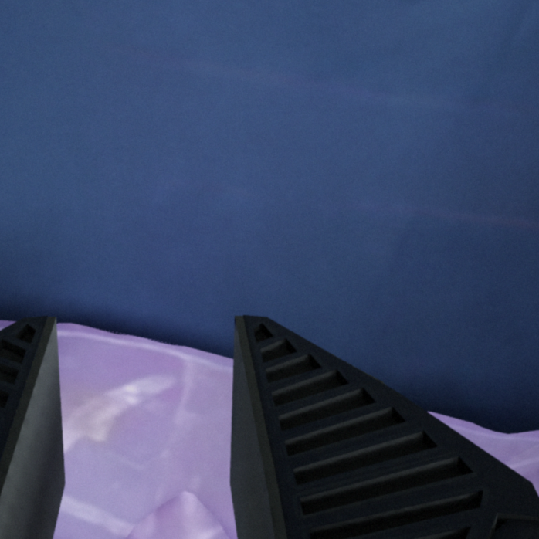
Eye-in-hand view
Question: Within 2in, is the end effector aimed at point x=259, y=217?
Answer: Yes

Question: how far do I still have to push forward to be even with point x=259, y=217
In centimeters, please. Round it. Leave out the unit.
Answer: 8

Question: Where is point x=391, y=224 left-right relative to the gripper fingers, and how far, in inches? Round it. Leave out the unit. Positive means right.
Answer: +2

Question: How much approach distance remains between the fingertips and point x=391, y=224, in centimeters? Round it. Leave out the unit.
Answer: 9

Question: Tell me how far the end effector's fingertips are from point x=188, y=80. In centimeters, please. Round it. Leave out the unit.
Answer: 9

